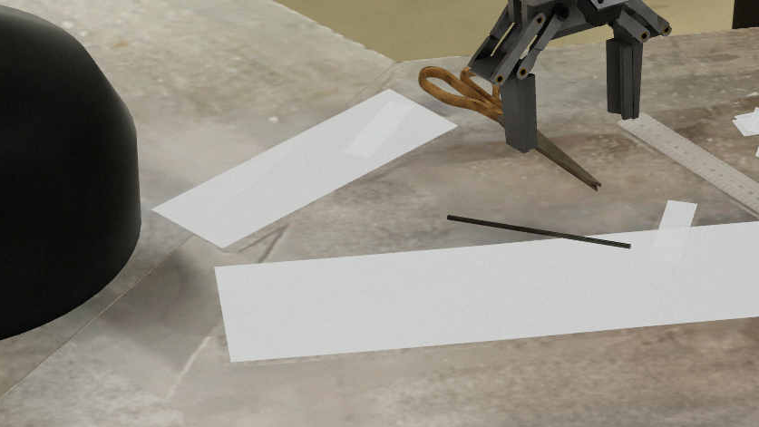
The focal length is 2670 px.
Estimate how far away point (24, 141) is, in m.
1.77
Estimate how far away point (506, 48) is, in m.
1.87
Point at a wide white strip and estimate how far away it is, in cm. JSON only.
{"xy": [729, 263], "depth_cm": 184.7}
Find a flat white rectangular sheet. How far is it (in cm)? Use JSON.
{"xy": [292, 164], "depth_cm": 196.9}
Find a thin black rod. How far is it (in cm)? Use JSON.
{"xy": [601, 240], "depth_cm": 186.4}
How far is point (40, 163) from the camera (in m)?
1.77
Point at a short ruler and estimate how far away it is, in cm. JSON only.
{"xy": [693, 162], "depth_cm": 196.0}
